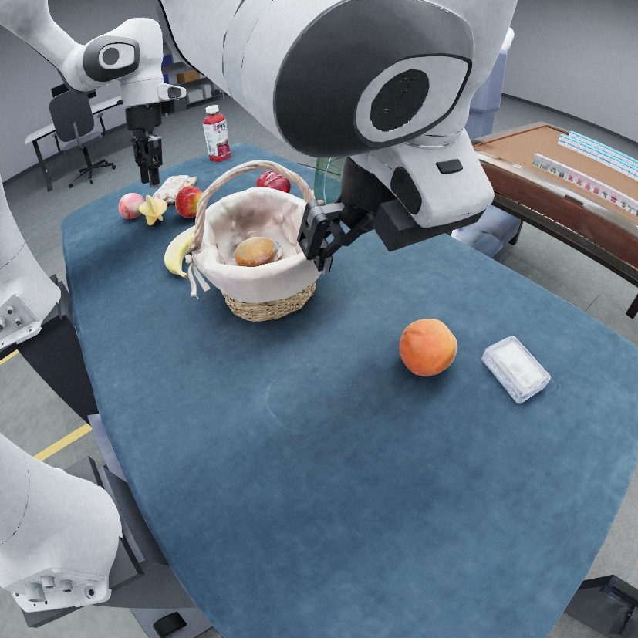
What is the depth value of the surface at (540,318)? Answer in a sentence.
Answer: The distance from the camera to the surface at (540,318) is 50.0cm.
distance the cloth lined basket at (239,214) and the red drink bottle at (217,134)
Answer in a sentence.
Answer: In the real scene, the cloth lined basket at (239,214) and the red drink bottle at (217,134) are separated by 57.4cm, point to point.
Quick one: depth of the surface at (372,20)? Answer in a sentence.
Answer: From the lens, the surface at (372,20) is about 8.9cm away.
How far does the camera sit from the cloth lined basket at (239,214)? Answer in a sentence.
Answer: The estimated depth of the cloth lined basket at (239,214) from the camera is 58.2cm.
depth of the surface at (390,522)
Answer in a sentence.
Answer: The surface at (390,522) is at a depth of 32.6cm.
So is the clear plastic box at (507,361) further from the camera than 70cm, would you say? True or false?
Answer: False
